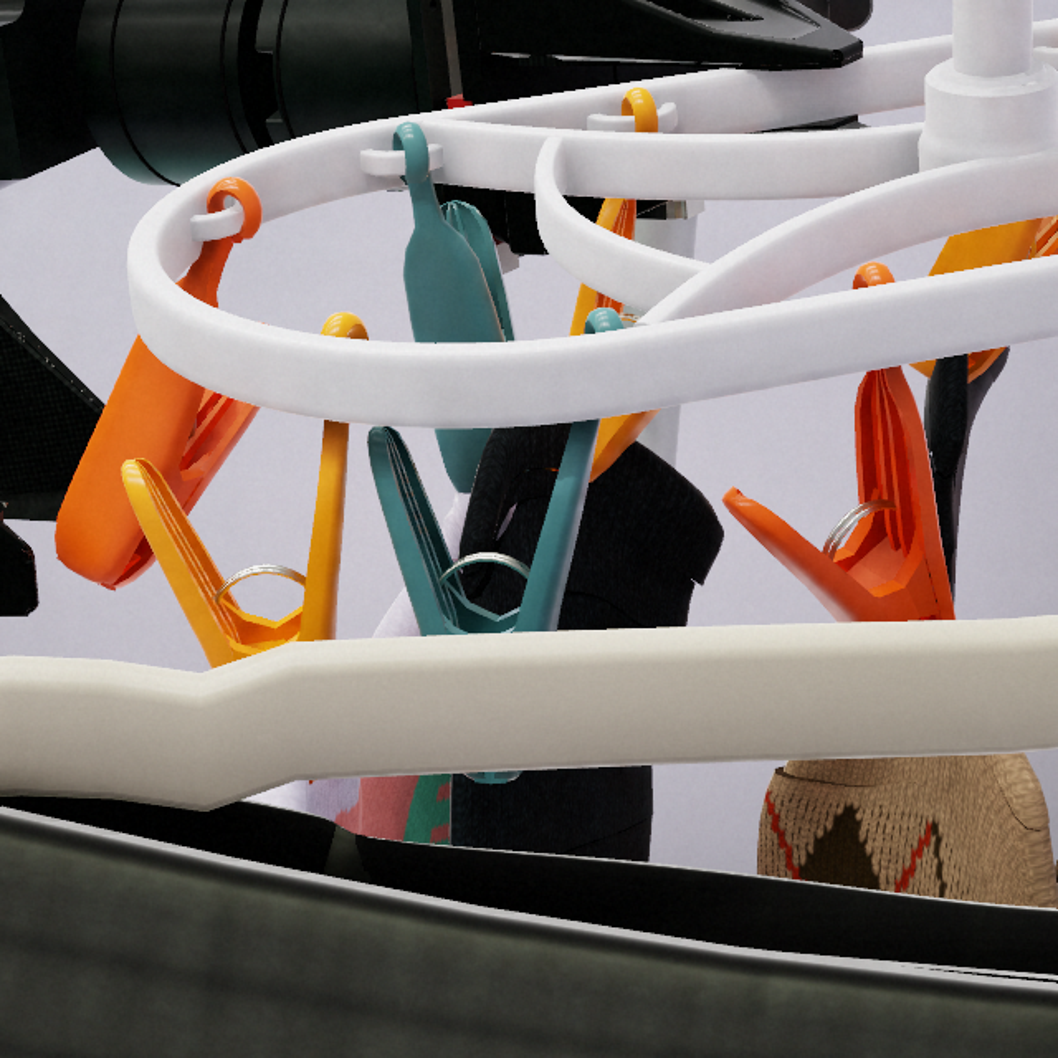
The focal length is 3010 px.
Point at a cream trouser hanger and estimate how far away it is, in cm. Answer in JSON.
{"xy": [184, 723], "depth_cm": 31.3}
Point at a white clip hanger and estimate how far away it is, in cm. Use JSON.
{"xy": [215, 386], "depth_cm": 47.0}
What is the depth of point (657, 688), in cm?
31.7
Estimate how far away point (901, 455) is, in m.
0.487
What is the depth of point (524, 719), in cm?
31.7
